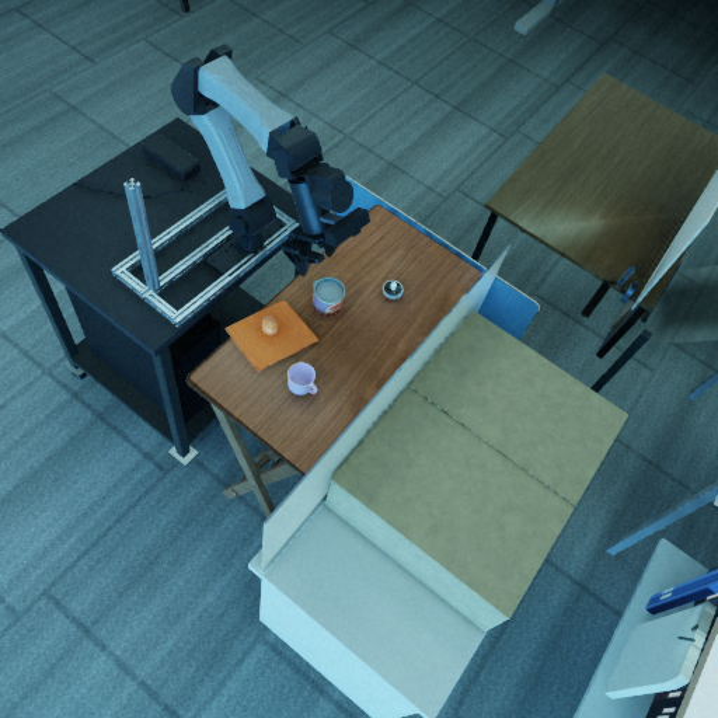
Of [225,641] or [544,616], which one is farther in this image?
[544,616]

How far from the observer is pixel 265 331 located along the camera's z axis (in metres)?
1.31

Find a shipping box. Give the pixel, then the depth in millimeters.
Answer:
(494, 509), 1184 millimeters

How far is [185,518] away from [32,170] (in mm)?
1444

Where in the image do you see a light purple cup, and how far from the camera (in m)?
(306, 373), 1.288 m

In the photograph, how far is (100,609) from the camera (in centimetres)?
167.0

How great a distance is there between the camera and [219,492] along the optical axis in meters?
1.87

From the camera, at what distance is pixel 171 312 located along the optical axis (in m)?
1.35

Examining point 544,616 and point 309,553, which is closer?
point 309,553

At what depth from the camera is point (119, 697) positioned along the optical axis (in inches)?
62.10

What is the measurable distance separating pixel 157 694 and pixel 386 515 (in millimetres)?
881

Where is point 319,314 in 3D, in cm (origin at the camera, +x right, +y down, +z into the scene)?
(-8.4, -9.3, 137.9)

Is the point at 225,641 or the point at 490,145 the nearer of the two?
the point at 225,641

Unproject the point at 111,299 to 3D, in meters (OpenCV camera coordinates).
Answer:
(-0.516, -0.124, 1.365)

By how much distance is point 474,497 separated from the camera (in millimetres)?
1191

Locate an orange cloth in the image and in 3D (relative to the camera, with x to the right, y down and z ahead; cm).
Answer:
[293, 337], at (-13.3, -4.4, 133.3)

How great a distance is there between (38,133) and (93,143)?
0.20 meters

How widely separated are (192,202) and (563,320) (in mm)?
1419

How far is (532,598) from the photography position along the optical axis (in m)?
1.84

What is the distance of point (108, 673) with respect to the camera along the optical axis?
5.248 feet
